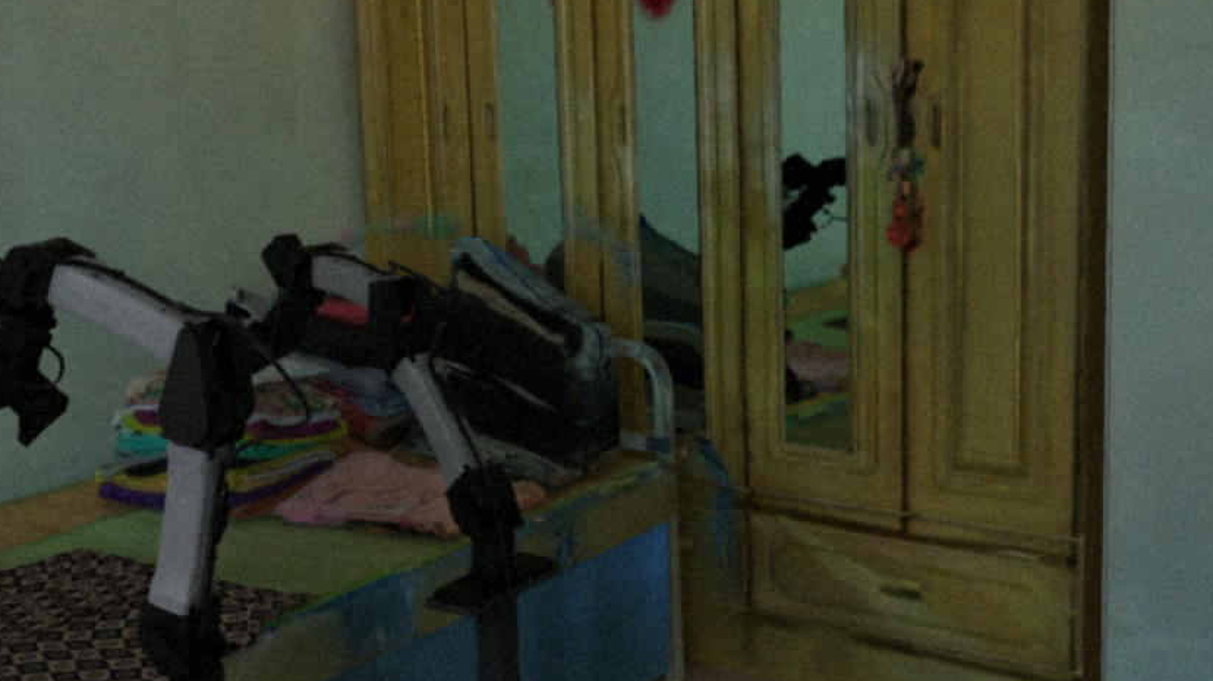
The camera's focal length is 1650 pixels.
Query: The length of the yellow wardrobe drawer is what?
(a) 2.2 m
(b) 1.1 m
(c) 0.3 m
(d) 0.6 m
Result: (d) 0.6 m
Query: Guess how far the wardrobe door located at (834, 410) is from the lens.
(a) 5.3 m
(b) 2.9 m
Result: (b) 2.9 m
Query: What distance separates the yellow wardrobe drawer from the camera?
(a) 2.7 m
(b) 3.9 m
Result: (a) 2.7 m
